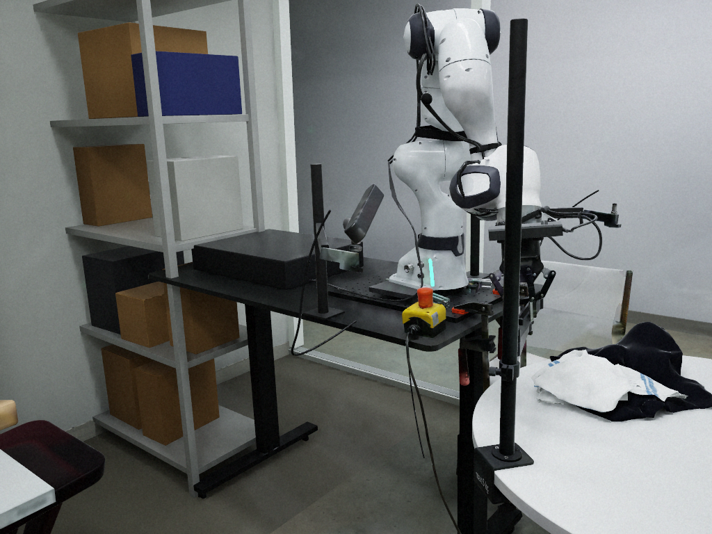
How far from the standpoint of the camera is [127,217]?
8.368ft

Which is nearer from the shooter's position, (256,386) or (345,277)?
(345,277)

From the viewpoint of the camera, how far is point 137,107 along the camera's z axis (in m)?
2.048

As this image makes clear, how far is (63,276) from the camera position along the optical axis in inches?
97.74

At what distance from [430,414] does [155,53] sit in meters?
1.902

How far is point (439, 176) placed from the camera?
1.565m

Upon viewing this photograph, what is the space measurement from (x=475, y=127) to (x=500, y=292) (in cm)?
37.5

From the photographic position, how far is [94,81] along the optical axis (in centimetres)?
218.9

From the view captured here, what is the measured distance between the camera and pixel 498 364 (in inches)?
91.57

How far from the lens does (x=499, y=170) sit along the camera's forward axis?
3.954ft

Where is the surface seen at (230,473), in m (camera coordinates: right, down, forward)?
(-0.470, 0.772, 2.279)

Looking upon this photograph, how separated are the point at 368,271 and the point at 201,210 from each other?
635 millimetres

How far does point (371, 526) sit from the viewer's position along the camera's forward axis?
2046 millimetres

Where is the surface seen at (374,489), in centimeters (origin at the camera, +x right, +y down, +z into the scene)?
(6.8, 82.5, 225.0)

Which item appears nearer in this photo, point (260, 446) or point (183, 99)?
point (183, 99)

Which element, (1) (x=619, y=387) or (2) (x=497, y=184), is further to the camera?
(1) (x=619, y=387)

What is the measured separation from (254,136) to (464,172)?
1.194m
